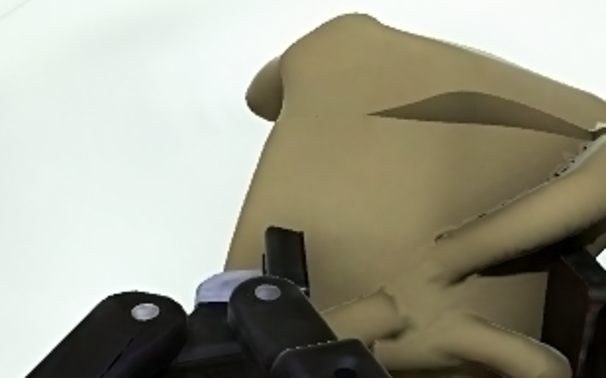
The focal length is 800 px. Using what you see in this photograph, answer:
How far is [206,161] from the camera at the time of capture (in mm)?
271

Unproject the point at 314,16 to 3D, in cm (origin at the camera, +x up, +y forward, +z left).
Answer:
(6.4, 29.7, -0.4)

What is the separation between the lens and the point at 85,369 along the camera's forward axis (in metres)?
0.104

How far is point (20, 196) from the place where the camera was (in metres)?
0.274

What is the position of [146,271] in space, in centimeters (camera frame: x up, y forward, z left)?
(-2.6, 25.7, 5.1)

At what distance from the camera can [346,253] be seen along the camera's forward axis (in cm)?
15.1

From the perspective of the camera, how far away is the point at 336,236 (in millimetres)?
151

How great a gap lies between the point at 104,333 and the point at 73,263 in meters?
0.157

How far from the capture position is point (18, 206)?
10.73 inches

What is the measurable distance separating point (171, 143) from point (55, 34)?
0.295 feet

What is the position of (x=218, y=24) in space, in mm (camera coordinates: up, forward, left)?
(63, 304, 32)

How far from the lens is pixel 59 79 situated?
297mm

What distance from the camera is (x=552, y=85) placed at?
15.8cm

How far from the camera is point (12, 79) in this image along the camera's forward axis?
307mm

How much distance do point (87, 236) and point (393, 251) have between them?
0.146 metres
